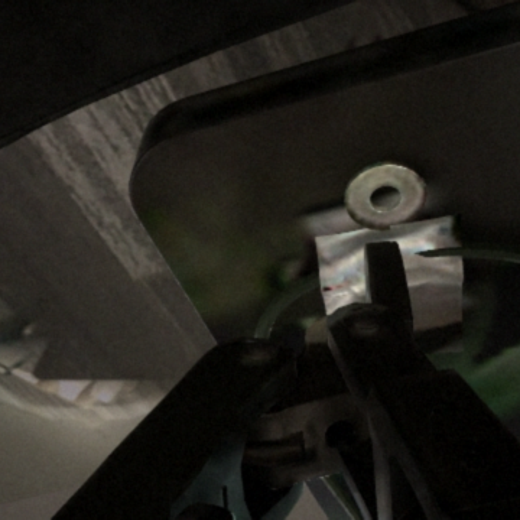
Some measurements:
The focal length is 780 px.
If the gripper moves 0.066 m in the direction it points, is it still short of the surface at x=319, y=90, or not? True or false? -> false
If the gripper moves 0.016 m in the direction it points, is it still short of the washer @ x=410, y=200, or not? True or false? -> true
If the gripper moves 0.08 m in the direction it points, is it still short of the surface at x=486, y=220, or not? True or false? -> false
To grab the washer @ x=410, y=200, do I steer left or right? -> left
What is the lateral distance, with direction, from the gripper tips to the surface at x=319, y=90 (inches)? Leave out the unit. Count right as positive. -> -1.4
